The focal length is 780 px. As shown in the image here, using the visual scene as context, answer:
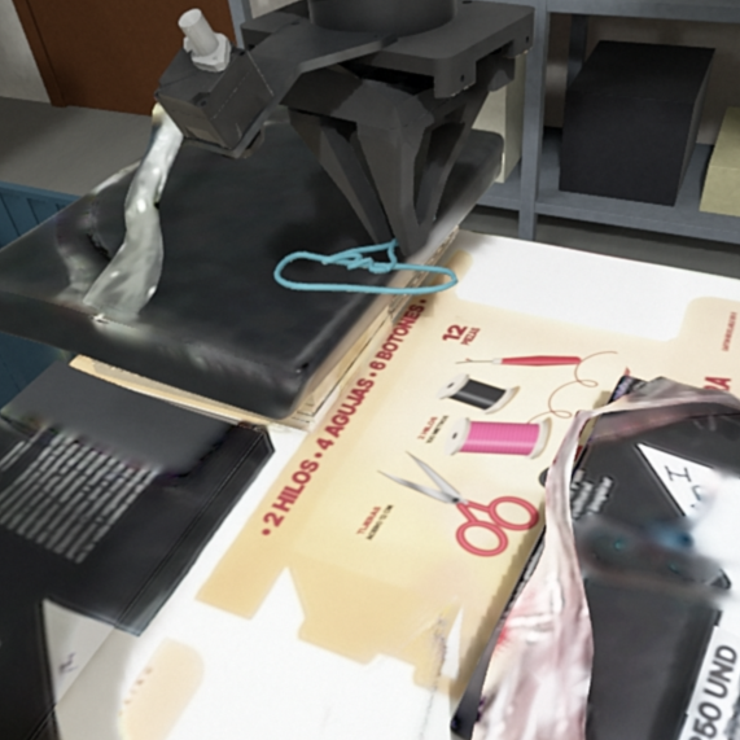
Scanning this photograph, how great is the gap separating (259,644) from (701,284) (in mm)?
396

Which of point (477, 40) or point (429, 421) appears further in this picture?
point (429, 421)

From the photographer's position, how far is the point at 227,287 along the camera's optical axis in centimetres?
42.6

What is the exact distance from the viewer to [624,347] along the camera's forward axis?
1.687 ft

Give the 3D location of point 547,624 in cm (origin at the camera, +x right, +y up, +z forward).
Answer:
(6.5, -9.2, 27.8)

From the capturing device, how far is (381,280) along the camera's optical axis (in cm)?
42.5

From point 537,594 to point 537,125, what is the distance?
5.919 ft

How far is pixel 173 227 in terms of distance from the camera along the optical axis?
1.587 ft

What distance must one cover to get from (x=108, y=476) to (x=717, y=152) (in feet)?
6.15

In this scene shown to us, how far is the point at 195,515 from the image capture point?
17.32 inches

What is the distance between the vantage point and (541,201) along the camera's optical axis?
2062 mm

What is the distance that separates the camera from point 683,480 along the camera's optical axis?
0.35 meters

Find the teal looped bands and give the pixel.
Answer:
(384,268)

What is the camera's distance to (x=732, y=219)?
1917 mm

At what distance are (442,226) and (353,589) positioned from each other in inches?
9.13

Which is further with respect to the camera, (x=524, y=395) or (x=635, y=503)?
(x=524, y=395)

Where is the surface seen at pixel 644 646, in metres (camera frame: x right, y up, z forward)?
(0.106, -0.107, 0.295)

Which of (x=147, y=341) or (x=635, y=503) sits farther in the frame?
(x=147, y=341)
